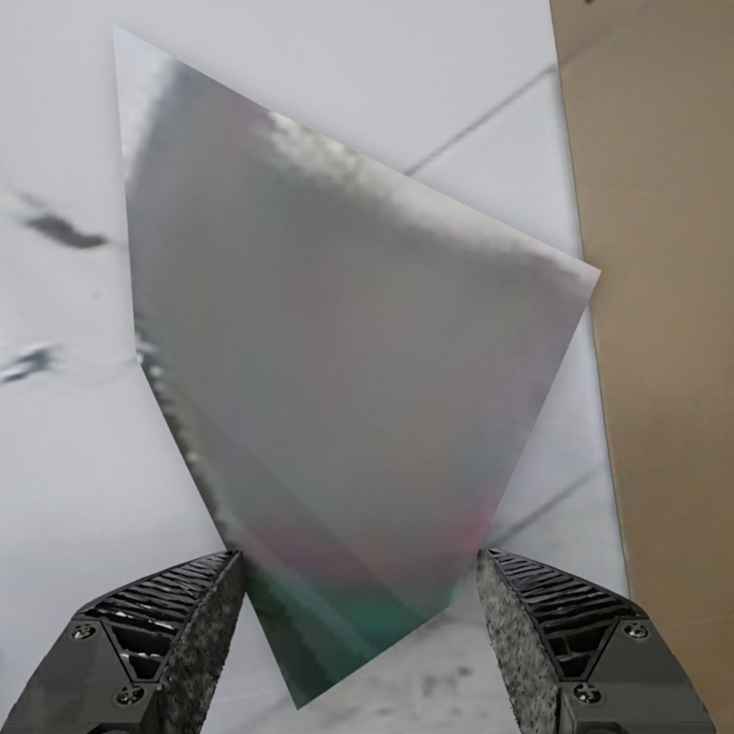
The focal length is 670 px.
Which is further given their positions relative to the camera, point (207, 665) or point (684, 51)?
point (684, 51)

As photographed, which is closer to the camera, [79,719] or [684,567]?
[79,719]

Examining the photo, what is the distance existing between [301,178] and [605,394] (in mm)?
109

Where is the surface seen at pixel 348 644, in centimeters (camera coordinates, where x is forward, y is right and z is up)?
(19.1, -0.5, -7.9)

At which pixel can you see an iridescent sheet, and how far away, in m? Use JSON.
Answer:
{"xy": [352, 303], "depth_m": 0.170}

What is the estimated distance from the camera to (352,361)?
17.4cm

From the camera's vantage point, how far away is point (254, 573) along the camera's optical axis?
186 mm

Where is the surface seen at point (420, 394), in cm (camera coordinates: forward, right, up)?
(17.6, 1.4, -0.7)

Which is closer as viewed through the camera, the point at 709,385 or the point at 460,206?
the point at 460,206

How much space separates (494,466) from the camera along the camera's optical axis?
18.0cm

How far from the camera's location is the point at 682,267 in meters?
0.193

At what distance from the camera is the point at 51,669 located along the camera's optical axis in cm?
12.6

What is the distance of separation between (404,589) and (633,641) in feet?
0.226

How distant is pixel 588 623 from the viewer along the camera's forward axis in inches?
5.62

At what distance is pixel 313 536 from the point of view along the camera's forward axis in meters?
0.184

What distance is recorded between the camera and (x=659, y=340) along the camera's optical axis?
0.647ft

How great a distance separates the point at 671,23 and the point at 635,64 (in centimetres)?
1.3

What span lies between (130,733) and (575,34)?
191mm
